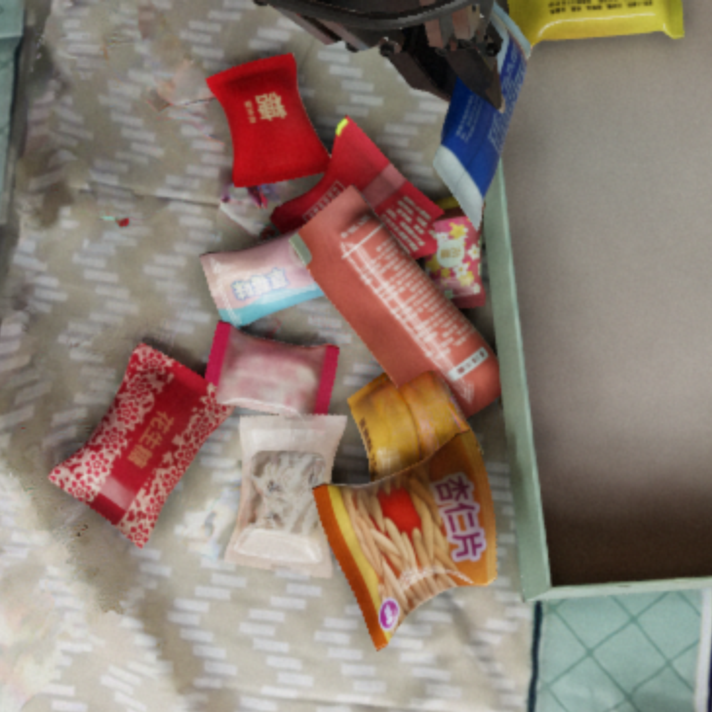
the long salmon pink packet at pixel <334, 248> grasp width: 1.7 inches.
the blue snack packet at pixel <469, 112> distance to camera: 22.1 inches.
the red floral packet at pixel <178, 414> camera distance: 24.9 inches.
